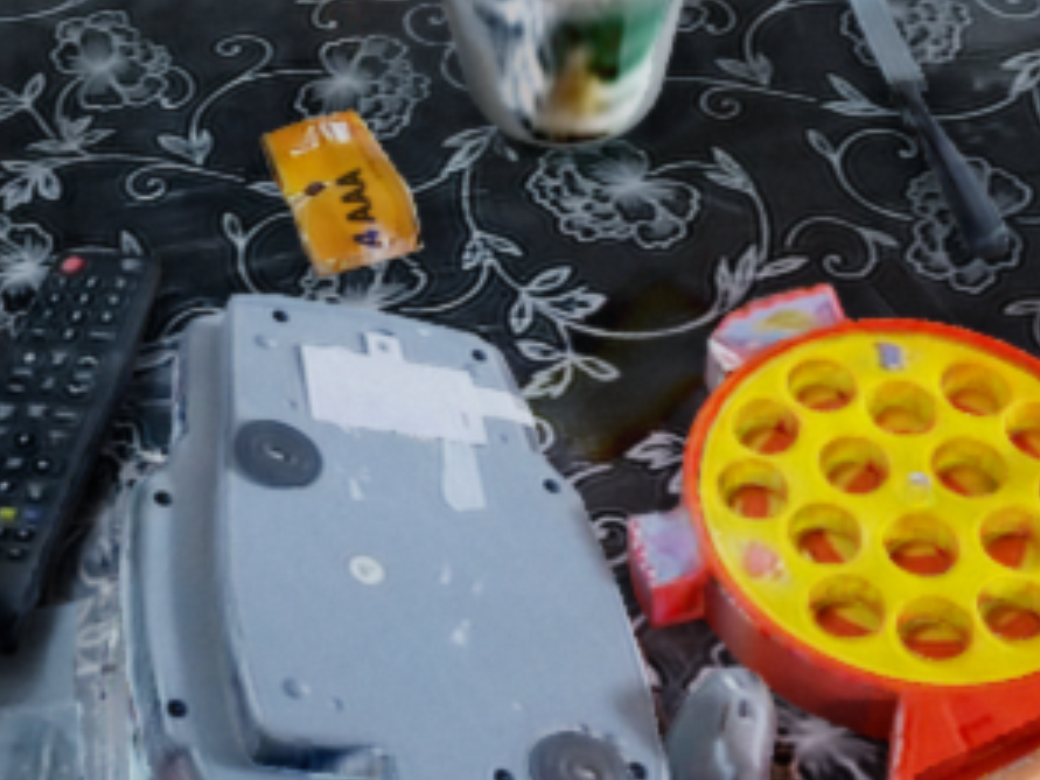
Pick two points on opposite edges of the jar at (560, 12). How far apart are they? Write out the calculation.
Real size ≈ 8.8 cm
Endpoints: (449, 15), (679, 9)
Size in pixels = √((679 - 449)² + (15 - 9)²) = 230 px
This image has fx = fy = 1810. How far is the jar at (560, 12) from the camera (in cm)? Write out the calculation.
Distance from the camera = focal length × real size / size in pixels = 1810 × 8.8 / 230 = 69.3 cm
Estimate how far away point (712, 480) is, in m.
0.57
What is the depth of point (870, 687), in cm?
51.7
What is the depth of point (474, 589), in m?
0.52
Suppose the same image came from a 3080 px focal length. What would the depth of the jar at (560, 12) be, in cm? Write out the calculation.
Distance from the camera = focal length × real size / size in pixels = 3080 × 8.8 / 230 = 117.8 cm
